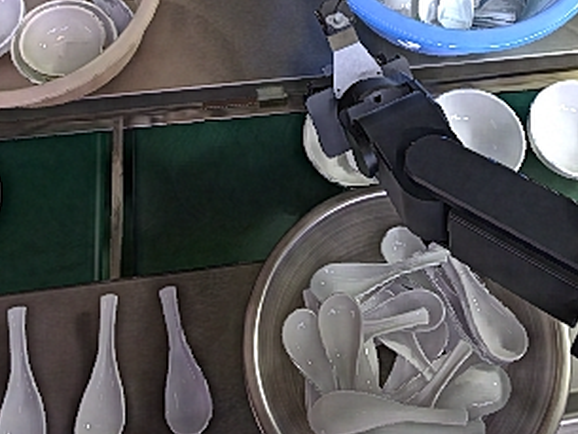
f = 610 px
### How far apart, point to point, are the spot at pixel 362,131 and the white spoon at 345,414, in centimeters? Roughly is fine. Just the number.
22

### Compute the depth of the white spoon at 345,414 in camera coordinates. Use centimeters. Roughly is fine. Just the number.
50

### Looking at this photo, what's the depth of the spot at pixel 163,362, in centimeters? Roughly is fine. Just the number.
59

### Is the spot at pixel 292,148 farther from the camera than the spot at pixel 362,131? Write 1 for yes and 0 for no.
1

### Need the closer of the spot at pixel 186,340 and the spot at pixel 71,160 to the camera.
spot at pixel 186,340

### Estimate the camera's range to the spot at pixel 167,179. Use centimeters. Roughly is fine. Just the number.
68

